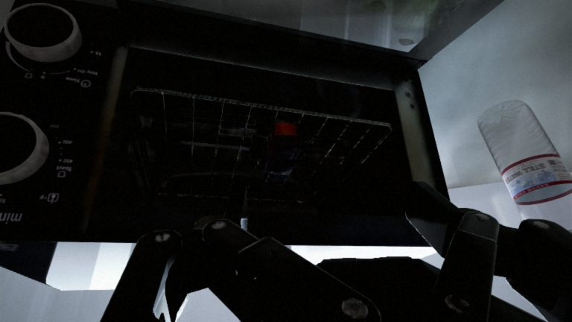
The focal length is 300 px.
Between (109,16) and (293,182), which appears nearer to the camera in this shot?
(109,16)

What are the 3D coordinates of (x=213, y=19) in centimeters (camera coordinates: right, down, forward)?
(-5.9, -11.5, 24.4)

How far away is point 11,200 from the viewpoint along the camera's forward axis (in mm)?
176

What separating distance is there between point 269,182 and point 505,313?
24.1cm

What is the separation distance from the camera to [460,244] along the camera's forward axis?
9.1 centimetres

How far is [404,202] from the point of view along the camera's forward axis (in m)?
0.279

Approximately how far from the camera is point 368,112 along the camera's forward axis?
13.89 inches

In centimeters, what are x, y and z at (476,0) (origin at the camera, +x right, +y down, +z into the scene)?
(14.1, -11.9, 22.2)

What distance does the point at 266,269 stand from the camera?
82 mm

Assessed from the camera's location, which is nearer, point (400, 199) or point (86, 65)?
point (86, 65)

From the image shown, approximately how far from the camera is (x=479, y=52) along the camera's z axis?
33.3 centimetres

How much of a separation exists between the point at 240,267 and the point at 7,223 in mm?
165

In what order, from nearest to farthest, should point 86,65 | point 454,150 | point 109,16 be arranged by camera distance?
1. point 86,65
2. point 109,16
3. point 454,150

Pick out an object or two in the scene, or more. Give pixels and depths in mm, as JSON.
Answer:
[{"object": "wire rack", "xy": [264, 106], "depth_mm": 262}]

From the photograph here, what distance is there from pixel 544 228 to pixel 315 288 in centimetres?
9.2

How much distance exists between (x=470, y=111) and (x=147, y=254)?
1.515 ft

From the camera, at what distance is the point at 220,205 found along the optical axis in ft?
1.499

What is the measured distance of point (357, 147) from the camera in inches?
14.72
